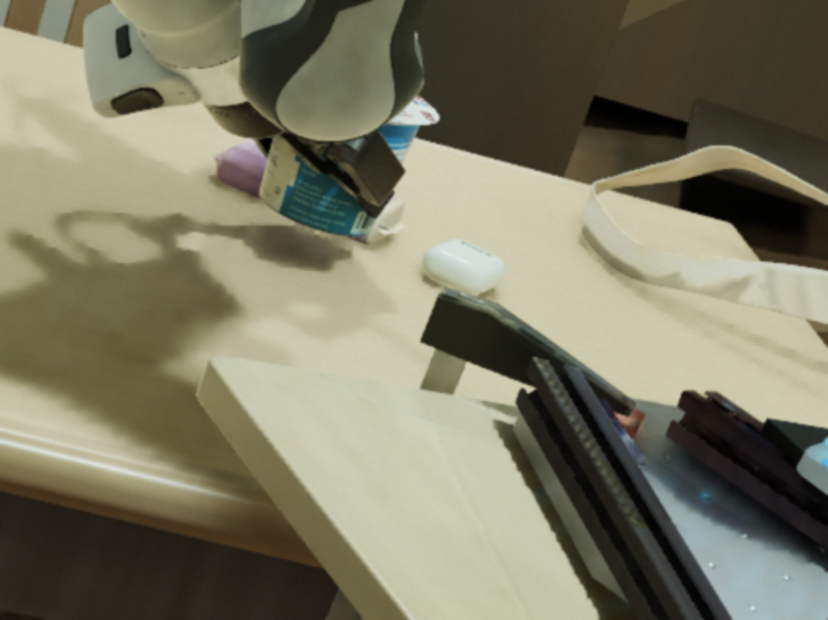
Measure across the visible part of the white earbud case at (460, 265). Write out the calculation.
Actual size ~ 5.1 cm
Endpoints: (427, 250), (499, 283)
Size in pixels = sqrt((499 - 427)**2 + (283 - 250)**2) = 79 px
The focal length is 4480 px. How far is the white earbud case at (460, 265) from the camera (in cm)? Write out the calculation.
Distance from the camera = focal length * actual size / size in pixels = 4480 * 5.1 / 79 = 289.2 cm
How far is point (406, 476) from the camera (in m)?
1.998
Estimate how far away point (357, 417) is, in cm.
205.0
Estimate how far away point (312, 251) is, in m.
2.751
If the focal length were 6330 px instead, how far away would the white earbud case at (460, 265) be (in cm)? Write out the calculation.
Distance from the camera = focal length * actual size / size in pixels = 6330 * 5.1 / 79 = 408.6 cm
